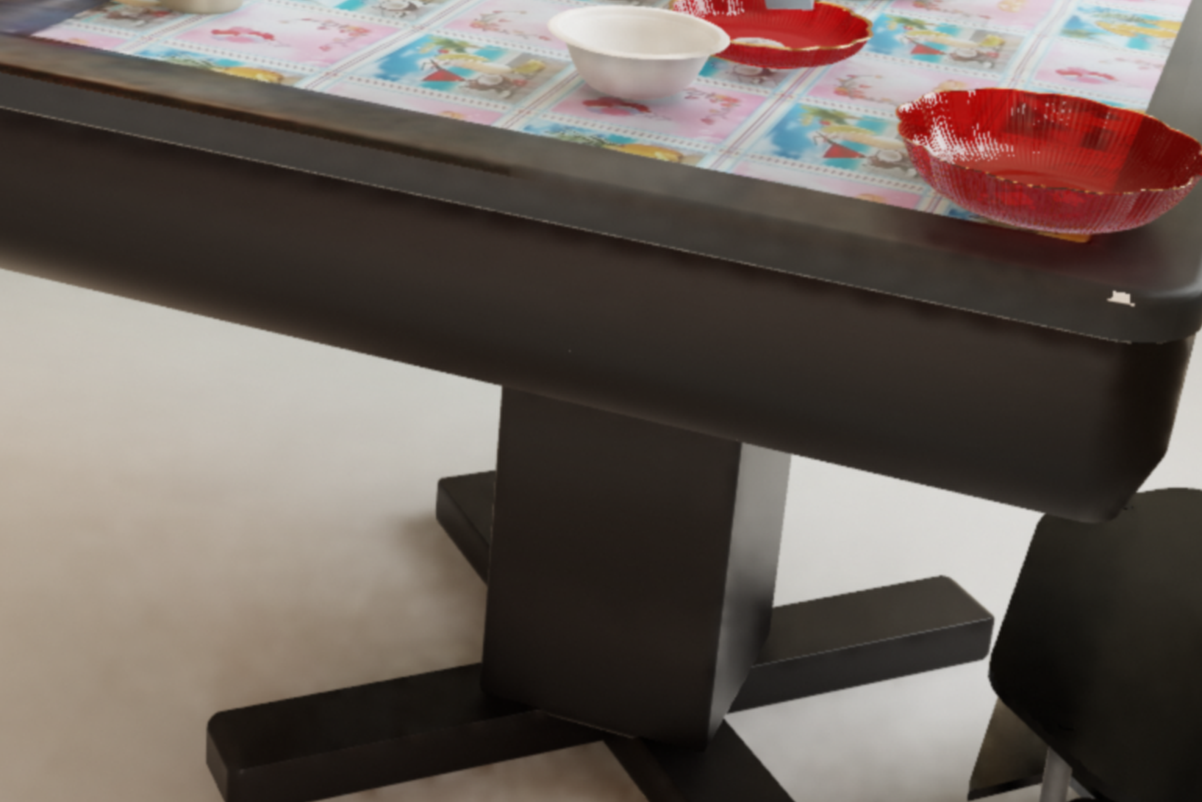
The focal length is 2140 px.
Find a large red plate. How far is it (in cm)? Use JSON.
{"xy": [1018, 149], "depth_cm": 148.4}
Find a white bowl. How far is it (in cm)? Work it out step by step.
Position in the image: (671, 47)
Edge pixels: (568, 53), (718, 53)
Size in pixels = 718 - 568 = 150 px
Physical size ~ 10.9 cm
Distance from the camera = focal length * physical size / size in pixels = 2140 * 10.9 / 150 = 155.5 cm
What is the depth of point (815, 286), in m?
1.36
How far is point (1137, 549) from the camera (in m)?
1.89
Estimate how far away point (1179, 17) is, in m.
1.92
